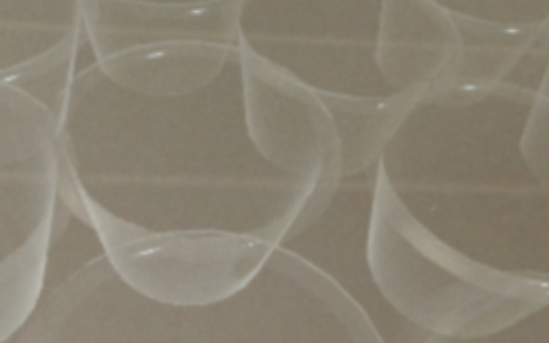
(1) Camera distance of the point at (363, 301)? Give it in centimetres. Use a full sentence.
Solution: The point at (363, 301) lies at roughly 11.7 centimeters from the camera.
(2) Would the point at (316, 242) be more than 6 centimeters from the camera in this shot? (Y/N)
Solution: Y.
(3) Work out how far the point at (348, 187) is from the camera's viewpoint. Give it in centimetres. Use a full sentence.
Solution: The depth at the point at (348, 187) is 13.6 centimeters.
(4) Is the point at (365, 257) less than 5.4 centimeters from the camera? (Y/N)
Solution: N.
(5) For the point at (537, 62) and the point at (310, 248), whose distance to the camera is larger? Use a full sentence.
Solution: Of the point at (537, 62) and the point at (310, 248), the one farther from the camera is the point at (537, 62).
